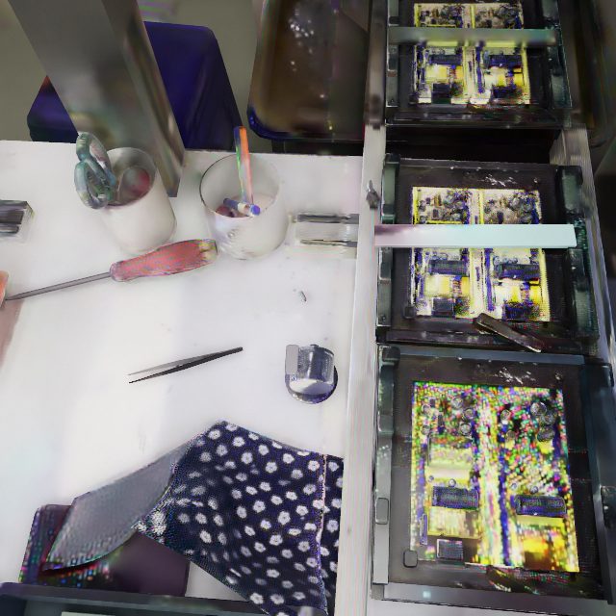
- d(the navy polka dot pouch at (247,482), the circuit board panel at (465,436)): 206 millimeters
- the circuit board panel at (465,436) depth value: 552 millimeters
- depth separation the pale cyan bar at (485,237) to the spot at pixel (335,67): 354 millimeters
